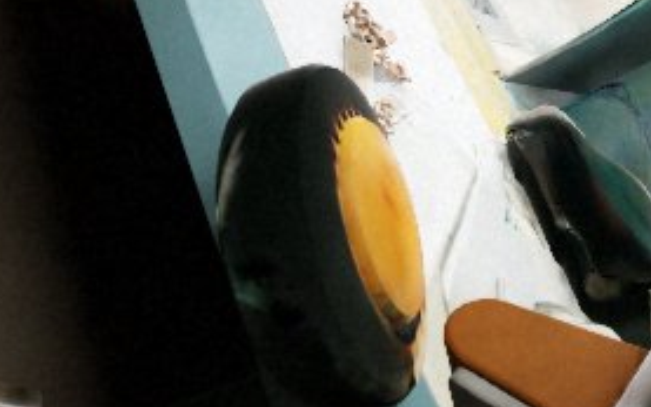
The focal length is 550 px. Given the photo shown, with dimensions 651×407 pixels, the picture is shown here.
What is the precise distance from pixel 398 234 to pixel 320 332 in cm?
2.9

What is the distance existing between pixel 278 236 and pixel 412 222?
43mm

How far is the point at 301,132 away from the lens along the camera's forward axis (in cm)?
9.6

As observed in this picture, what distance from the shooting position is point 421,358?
0.422 feet

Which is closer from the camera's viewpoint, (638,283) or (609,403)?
(609,403)

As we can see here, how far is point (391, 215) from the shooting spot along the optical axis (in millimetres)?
111

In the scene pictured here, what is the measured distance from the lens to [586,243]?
24.6cm

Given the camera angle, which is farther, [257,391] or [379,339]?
[257,391]

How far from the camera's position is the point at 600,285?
24.5cm

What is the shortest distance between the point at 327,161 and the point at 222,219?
2.2cm

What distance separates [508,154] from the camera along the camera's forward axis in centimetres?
26.9

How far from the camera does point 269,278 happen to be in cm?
9.2

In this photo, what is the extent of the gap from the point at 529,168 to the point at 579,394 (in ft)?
0.601

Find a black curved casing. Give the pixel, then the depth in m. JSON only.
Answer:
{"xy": [574, 203], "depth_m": 0.252}

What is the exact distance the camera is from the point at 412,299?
0.119 m

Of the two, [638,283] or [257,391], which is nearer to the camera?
[638,283]

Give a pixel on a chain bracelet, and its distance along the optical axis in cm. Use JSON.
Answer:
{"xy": [360, 31], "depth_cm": 20.7}

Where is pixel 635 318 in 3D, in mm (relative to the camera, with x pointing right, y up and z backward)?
(136, -47, -252)

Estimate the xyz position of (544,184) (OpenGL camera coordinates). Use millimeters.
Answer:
(100, 11, -252)
